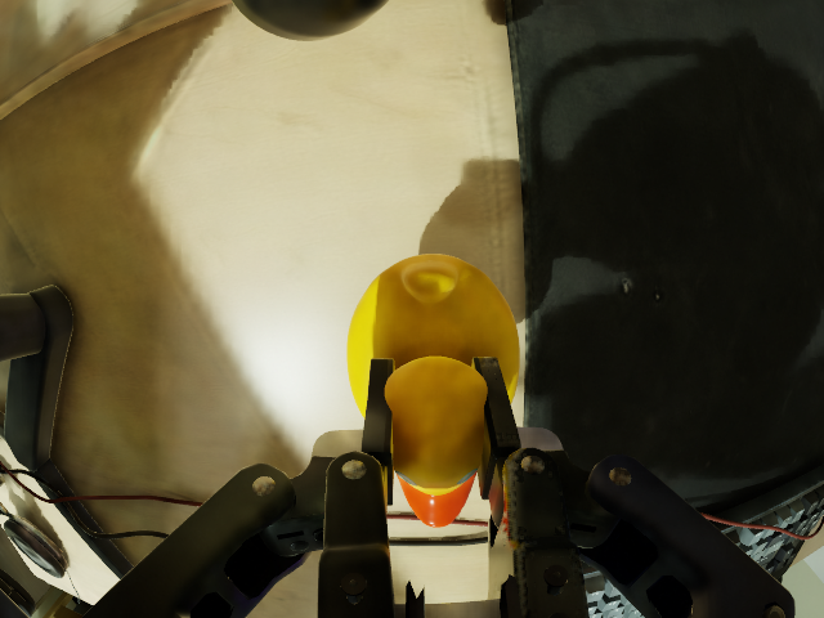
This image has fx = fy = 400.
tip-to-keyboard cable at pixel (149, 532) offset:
20.4 cm to the left / 17.4 cm down / 1.8 cm forward
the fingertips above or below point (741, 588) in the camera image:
above
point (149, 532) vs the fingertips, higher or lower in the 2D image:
lower
